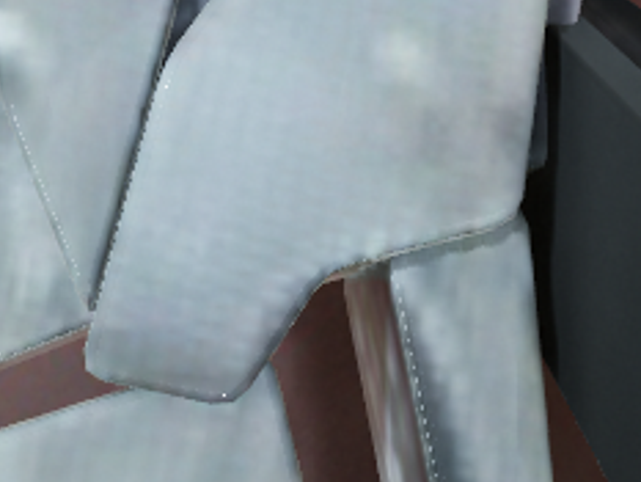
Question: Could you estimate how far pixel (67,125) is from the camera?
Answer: approx. 74 millimeters

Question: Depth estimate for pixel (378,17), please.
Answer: approx. 73 millimeters

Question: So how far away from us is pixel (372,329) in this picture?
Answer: approx. 82 millimeters

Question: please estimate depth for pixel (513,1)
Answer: approx. 74 millimeters

